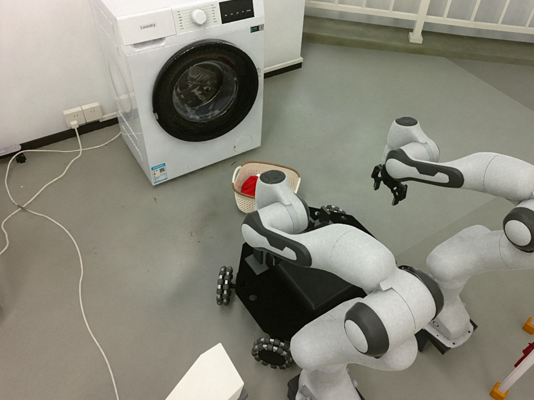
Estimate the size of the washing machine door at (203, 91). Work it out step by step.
Physical span ≈ 47.8 cm
Edge pixels: (164, 130), (244, 51)
Apparent span = √((244 - 164)² + (130 - 51)²) = 112 px
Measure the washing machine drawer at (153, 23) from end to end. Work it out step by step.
Physical span ≈ 20.4 cm
Edge pixels: (118, 31), (173, 20)
Apparent span = √((173 - 118)² + (31 - 20)²) = 56 px
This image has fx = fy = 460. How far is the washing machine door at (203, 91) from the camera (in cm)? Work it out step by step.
Distance from the camera = focal length · physical span / apparent span = 460 · 47.8 / 112 = 196.3 cm
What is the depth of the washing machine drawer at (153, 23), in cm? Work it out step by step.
Distance from the camera = focal length · physical span / apparent span = 460 · 20.4 / 56 = 167.6 cm
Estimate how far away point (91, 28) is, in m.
2.13
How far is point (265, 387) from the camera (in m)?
1.55
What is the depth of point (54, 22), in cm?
201.9
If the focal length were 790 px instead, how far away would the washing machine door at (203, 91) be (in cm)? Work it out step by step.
Distance from the camera = focal length · physical span / apparent span = 790 · 47.8 / 112 = 337.2 cm
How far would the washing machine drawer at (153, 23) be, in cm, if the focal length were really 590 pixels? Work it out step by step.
Distance from the camera = focal length · physical span / apparent span = 590 · 20.4 / 56 = 214.9 cm
